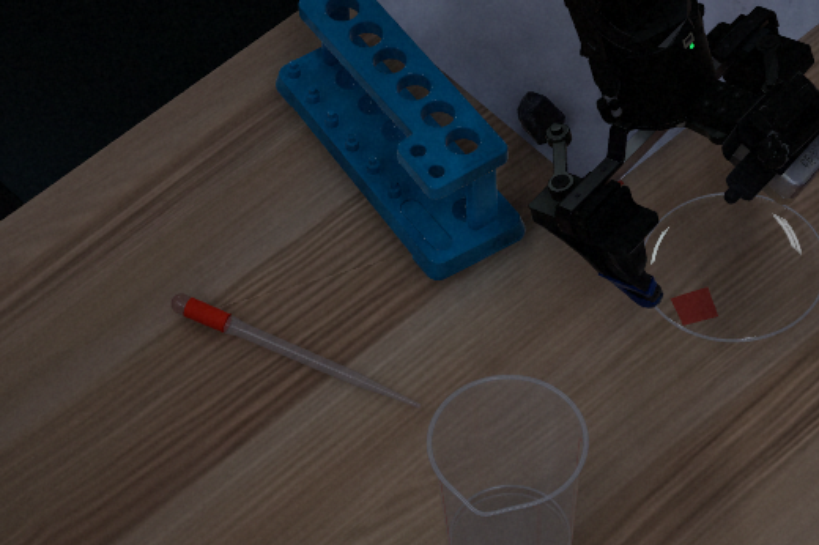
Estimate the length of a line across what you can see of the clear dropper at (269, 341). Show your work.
True span ≈ 14.4 cm
Opposite edges: (171, 299), (420, 406)
Span in the image = sqrt((420 - 171)^2 + (406 - 299)^2) = 271 px
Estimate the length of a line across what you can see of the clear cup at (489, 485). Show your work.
True span ≈ 6.6 cm
Opposite edges: (439, 485), (578, 485)
Span in the image = 578 - 439 = 139 px
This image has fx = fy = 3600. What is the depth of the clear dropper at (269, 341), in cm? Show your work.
Distance = focal length * true span / span in the image = 3600 * 14.4 / 271 = 191.3 cm
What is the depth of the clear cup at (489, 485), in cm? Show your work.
Distance = focal length * true span / span in the image = 3600 * 6.6 / 139 = 170.9 cm
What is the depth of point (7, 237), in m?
1.90
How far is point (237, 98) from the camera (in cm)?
196.0
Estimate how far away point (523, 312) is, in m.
1.88
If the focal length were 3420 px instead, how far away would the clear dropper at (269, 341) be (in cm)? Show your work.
Distance = focal length * true span / span in the image = 3420 * 14.4 / 271 = 181.7 cm
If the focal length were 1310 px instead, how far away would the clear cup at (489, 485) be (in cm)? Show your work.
Distance = focal length * true span / span in the image = 1310 * 6.6 / 139 = 62.2 cm
